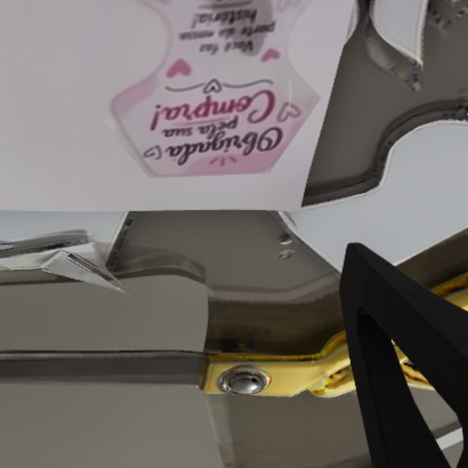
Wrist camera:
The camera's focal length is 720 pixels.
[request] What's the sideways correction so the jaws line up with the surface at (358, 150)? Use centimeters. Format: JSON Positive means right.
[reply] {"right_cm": 5}
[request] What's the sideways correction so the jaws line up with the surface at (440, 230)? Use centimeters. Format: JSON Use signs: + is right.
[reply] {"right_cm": 8}
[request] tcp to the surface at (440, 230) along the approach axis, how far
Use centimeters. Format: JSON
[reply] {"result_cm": 4}
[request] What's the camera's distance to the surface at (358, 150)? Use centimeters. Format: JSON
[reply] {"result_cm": 19}
